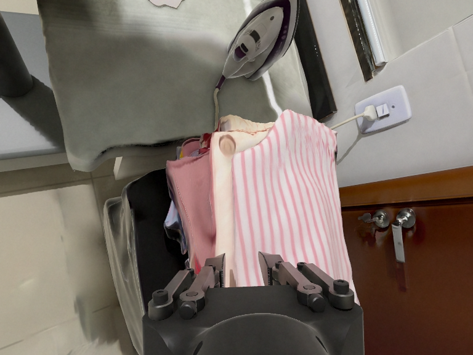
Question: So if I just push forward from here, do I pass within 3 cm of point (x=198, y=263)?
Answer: no

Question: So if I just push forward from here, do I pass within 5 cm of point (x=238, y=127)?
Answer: no

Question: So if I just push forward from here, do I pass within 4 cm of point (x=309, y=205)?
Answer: no

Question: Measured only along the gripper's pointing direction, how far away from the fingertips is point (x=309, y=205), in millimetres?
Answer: Point (x=309, y=205) is 52 mm ahead.

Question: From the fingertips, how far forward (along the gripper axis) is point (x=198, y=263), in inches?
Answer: Approximately 1.4 in.

